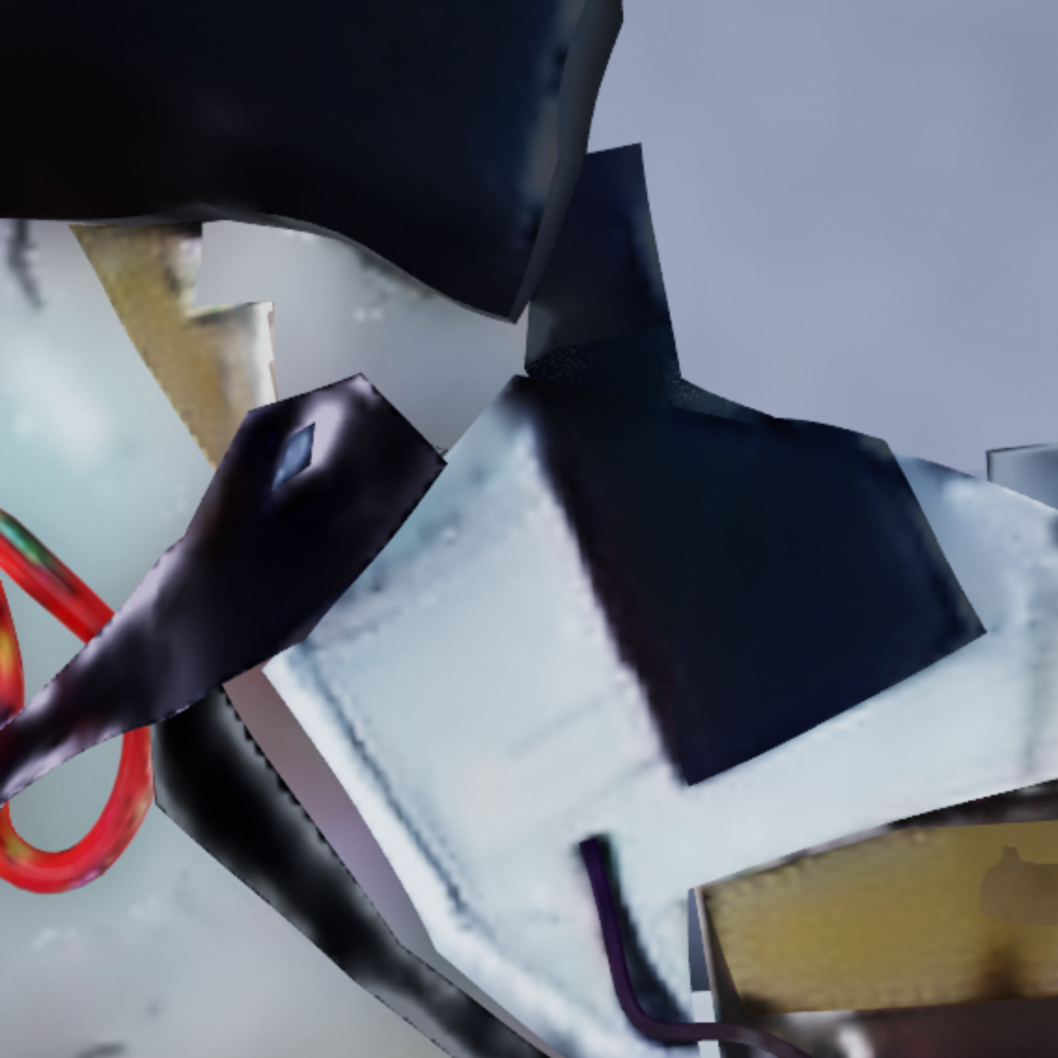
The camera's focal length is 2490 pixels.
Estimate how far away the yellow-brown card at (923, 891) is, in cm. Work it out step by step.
Actual span ≈ 4.8 cm
Edge pixels: (919, 828), (932, 1005)
Apparent span = √((932 - 919)² + (1005 - 828)²) = 177 px
Depth = focal length × actual span / apparent span = 2490 × 4.8 / 177 = 67.5 cm
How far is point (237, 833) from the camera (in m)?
0.66
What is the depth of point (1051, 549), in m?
0.66
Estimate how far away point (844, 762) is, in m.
0.67
